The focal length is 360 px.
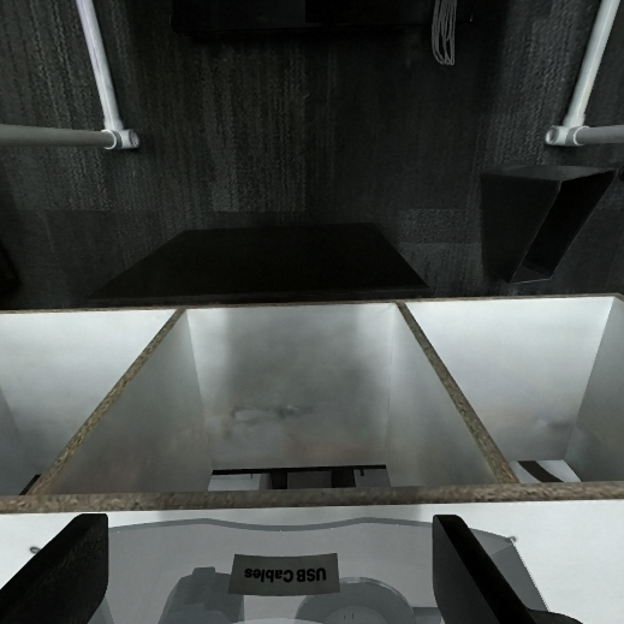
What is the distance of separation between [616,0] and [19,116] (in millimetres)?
1331

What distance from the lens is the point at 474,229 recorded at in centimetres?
94.0

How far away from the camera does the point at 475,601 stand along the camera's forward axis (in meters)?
0.074

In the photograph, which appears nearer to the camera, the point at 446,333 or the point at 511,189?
the point at 446,333

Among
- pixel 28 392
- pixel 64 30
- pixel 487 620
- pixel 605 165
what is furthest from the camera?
pixel 605 165

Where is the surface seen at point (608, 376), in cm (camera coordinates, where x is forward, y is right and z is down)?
(51.4, 41.7, 9.0)

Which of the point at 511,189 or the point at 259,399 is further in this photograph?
the point at 511,189

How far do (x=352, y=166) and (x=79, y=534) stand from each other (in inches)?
35.45

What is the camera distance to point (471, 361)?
53.7 cm

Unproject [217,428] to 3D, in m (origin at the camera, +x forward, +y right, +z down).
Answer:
(0.579, -0.151, 0.184)

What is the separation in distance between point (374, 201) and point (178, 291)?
577mm

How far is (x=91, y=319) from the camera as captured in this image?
1.627 feet

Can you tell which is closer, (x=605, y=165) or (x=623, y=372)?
(x=623, y=372)

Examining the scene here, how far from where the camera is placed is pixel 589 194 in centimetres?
68.9

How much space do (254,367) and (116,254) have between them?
0.660 m

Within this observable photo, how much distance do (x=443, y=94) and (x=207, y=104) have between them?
548 millimetres

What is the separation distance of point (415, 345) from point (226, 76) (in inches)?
29.75

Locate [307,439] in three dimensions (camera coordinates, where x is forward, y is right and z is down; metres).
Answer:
(0.592, -0.008, 0.204)

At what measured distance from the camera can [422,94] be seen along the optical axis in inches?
31.74

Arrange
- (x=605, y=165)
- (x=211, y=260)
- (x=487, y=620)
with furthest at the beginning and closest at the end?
(x=605, y=165) > (x=211, y=260) > (x=487, y=620)

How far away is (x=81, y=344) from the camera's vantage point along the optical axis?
512 millimetres

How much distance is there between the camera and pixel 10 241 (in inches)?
36.97

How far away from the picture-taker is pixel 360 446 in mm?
601
